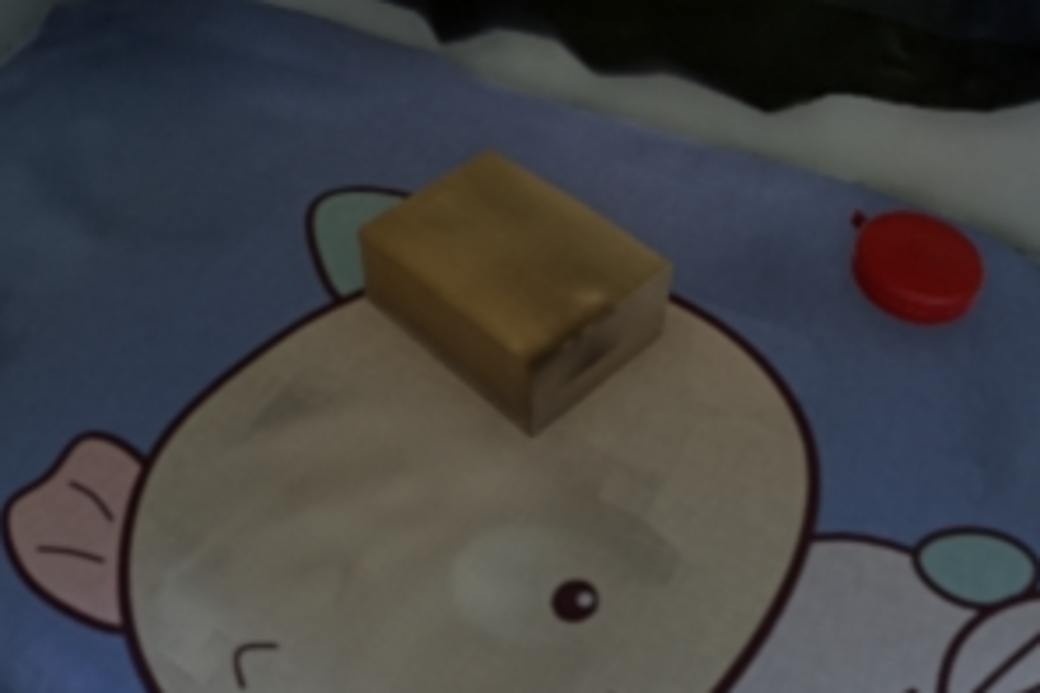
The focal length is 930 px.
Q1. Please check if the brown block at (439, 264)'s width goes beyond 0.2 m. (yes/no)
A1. no

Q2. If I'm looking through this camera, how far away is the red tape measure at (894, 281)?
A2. 0.296 m

